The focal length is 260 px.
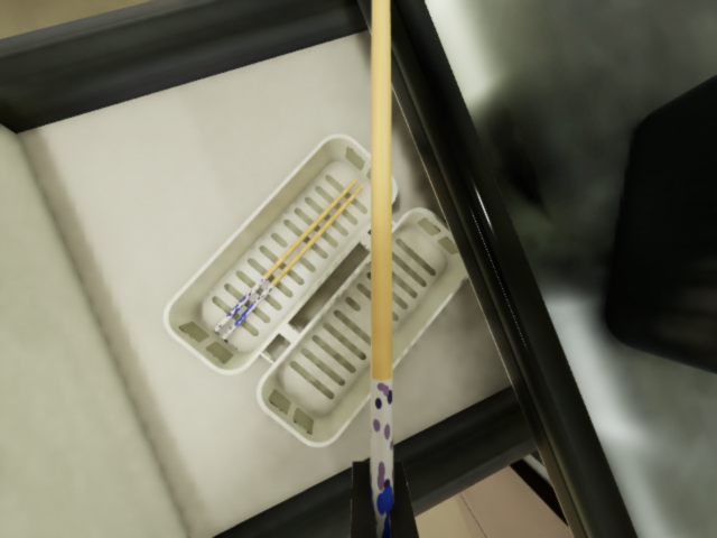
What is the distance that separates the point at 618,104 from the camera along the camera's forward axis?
0.467 ft

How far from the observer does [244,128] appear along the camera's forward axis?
0.304 meters

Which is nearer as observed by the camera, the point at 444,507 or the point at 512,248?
the point at 512,248

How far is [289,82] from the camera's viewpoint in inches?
12.26

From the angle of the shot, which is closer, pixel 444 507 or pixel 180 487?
pixel 180 487

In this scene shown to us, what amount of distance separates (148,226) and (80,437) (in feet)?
0.663

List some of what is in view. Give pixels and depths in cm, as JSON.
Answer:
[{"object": "chopstick", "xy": [320, 231], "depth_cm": 29.9}]

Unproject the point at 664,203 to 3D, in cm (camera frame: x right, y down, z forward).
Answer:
(13.9, -3.0, 11.8)

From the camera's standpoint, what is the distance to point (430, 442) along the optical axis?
303 mm

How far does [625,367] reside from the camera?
0.138 meters

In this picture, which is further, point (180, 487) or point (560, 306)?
point (180, 487)

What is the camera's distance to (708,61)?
0.150m

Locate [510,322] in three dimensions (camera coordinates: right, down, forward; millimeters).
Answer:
(83, 29, 141)

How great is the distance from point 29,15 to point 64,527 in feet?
4.923

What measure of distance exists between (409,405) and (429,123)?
302 millimetres

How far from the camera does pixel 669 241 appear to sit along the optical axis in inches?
4.47

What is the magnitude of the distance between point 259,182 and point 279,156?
0.128ft

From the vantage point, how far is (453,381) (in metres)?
0.324
